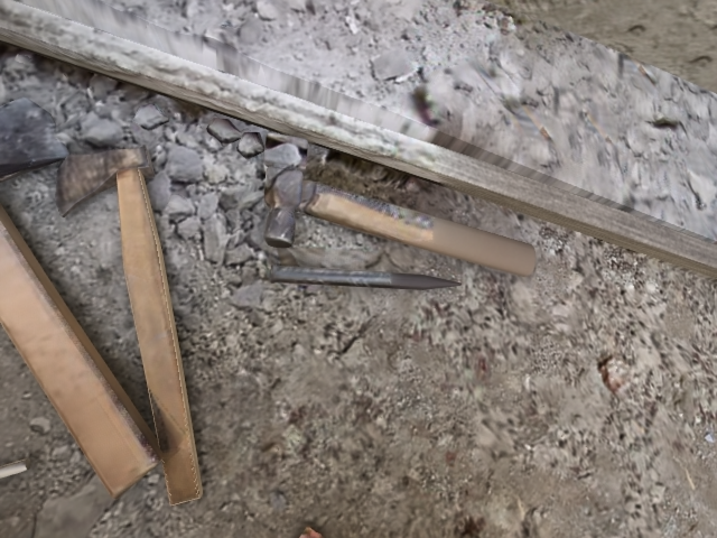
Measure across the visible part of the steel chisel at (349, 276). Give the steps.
Real span: about 19.1 cm
Edge pixels: (270, 273), (461, 282)
Span in the image = sqrt((461 - 270)^2 + (282 - 273)^2) = 191 px
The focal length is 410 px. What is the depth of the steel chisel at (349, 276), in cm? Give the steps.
Distance from the camera = focal length * real span / span in the image = 410 * 19.1 / 191 = 41.0 cm
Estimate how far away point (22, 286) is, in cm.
30.7
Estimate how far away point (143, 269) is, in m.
0.34
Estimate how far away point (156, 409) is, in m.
0.32
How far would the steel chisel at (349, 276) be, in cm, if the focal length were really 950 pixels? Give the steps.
Distance from the camera = focal length * real span / span in the image = 950 * 19.1 / 191 = 95.0 cm
